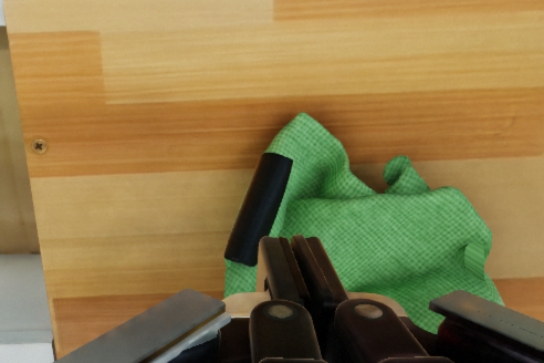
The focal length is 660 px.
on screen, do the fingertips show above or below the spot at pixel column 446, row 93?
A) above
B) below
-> B
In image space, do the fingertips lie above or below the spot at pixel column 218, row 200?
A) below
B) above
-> A
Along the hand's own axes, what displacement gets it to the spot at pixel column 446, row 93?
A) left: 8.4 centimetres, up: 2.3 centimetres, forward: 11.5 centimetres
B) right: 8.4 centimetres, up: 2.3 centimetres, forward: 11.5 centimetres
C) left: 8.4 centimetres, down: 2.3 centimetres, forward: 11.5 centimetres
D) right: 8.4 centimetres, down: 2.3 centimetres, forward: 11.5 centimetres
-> B
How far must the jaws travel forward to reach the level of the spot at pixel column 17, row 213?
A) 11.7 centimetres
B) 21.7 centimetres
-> B
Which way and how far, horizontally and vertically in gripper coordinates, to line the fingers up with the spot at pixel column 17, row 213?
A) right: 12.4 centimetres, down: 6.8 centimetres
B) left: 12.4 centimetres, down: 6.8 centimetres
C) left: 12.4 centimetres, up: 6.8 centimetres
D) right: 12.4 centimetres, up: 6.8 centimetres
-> B
